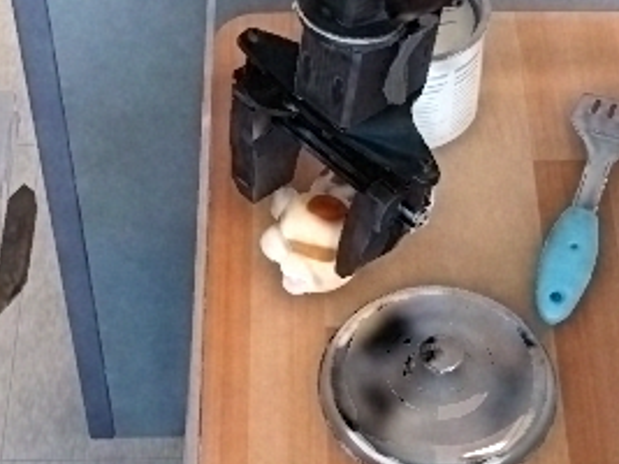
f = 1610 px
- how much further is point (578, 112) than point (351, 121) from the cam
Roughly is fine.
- 10 cm.
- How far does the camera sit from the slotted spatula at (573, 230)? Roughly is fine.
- 64 cm.
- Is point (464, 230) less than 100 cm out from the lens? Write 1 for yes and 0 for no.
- 1
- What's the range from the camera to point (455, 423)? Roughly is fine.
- 59 cm.
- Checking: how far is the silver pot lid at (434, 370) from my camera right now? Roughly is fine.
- 59 cm.
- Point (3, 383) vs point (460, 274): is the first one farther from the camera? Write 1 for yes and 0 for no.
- 1
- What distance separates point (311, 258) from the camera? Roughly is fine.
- 62 cm.
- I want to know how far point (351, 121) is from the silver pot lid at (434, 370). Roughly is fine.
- 10 cm.
